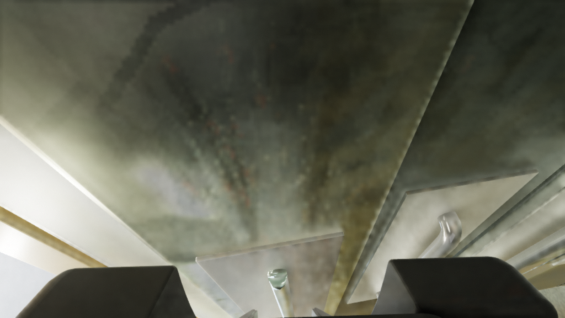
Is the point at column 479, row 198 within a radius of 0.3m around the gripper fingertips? yes
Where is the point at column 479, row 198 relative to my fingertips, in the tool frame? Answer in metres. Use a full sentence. The fingertips will meet the point at column 479, row 198 after a gripper-frame move of 0.088m right, 0.060m up and 0.010m forward.
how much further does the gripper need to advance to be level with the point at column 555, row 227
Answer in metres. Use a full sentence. Moving straight along its axis, the tool tip reaches the level of the point at column 555, row 227 after 0.052m.
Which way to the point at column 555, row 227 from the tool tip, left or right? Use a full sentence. To line up with the point at column 555, row 227, the gripper must shift right.
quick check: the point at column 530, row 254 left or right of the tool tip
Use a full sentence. Compared with the jaws, the point at column 530, row 254 is off to the right.
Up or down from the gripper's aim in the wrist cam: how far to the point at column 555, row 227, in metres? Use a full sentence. In the wrist view, the vertical jog that puts the tool tip in line with the point at column 555, row 227 is 0.013m up.
